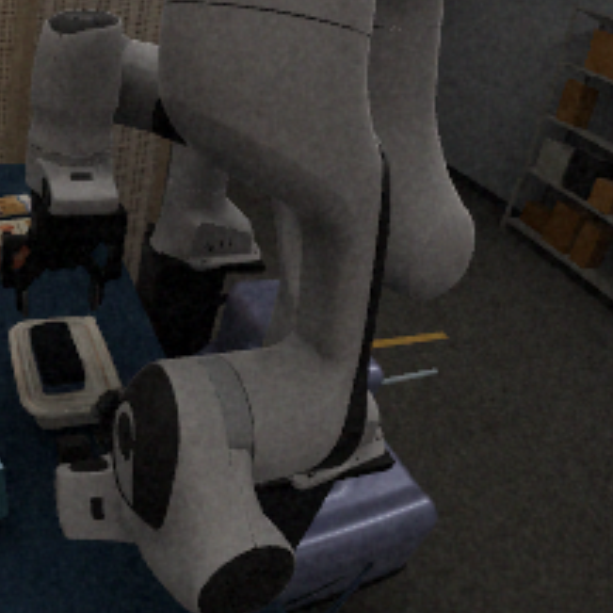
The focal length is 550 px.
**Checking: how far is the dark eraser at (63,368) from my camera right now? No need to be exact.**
61 centimetres.

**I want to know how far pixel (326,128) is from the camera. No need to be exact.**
25 centimetres.

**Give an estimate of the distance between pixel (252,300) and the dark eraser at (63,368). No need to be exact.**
39 centimetres.

